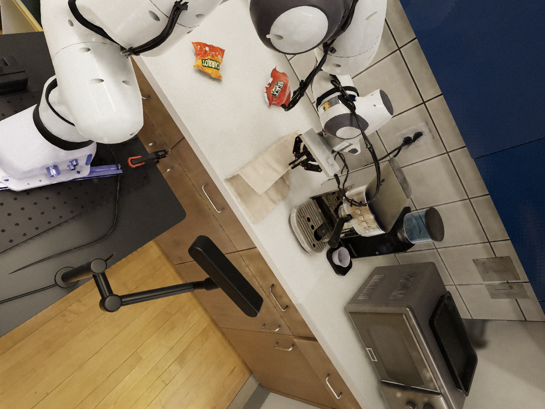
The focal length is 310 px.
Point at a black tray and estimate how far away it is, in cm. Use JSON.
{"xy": [442, 325], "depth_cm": 109.9}
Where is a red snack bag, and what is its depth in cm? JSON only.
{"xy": [279, 83], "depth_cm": 114.2}
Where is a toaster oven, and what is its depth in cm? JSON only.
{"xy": [398, 360], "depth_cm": 109.3}
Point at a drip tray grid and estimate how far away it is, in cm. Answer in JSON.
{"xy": [316, 215], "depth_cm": 114.7}
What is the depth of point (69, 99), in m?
0.451
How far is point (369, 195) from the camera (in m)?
0.929
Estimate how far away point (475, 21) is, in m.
0.635
